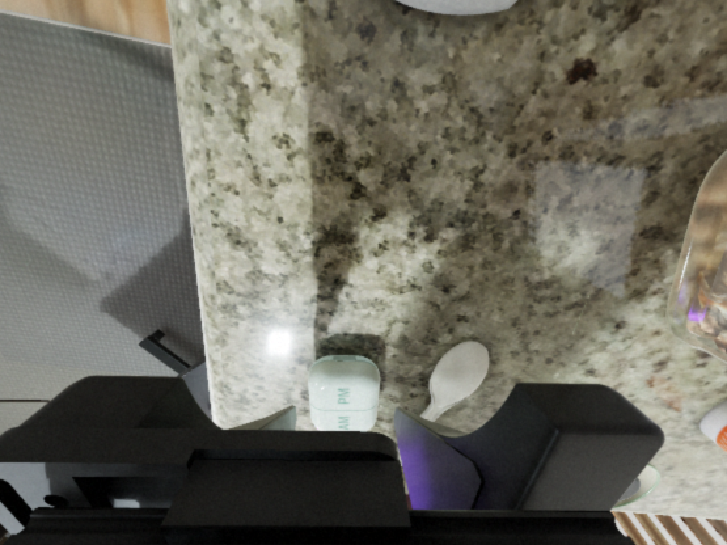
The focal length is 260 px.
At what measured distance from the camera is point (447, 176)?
0.127 meters

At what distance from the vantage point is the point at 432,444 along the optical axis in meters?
0.091

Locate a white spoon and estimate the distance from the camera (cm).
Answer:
(459,364), 16.4 cm

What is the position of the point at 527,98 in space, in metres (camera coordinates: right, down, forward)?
(0.068, -0.072, 0.116)

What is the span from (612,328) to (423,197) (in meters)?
0.149

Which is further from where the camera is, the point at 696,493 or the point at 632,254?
the point at 696,493

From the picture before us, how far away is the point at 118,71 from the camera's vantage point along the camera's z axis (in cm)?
86.1

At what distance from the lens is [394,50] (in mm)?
106

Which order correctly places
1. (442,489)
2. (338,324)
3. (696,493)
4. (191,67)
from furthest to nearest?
1. (696,493)
2. (338,324)
3. (191,67)
4. (442,489)

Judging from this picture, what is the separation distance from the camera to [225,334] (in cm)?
15.8

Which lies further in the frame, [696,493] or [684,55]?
[696,493]

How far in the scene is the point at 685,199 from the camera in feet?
0.451

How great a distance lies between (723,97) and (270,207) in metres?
0.201

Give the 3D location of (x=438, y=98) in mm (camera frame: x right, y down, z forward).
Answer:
(30, -72, 114)

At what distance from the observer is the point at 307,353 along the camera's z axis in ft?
0.548

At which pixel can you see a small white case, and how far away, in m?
(349,402), 0.157 m

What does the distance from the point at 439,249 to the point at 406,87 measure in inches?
2.92

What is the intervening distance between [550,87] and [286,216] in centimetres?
12.6

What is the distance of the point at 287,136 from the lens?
0.381ft
